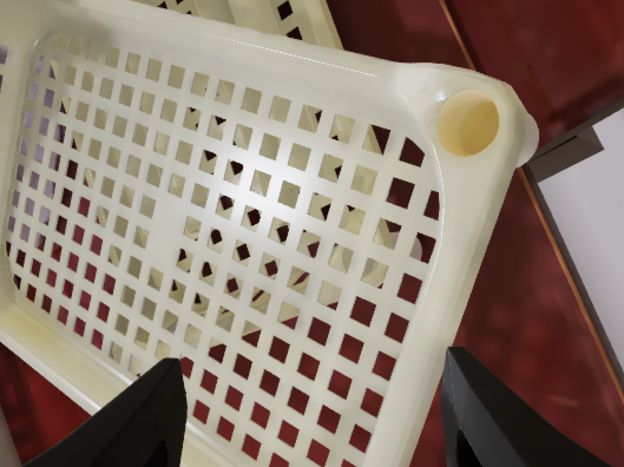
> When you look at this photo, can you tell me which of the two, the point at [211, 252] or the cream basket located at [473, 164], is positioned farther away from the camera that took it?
The point at [211, 252].
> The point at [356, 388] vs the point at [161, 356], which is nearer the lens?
The point at [356, 388].
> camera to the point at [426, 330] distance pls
16.6cm.
